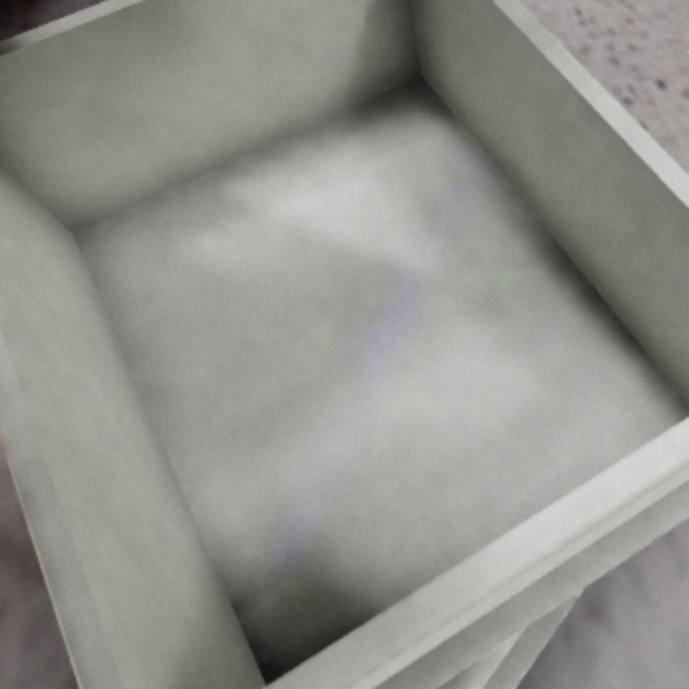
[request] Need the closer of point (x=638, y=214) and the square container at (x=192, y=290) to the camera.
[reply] point (x=638, y=214)
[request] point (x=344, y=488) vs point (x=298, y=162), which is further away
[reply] point (x=298, y=162)
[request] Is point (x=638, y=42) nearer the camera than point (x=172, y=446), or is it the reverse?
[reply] point (x=172, y=446)
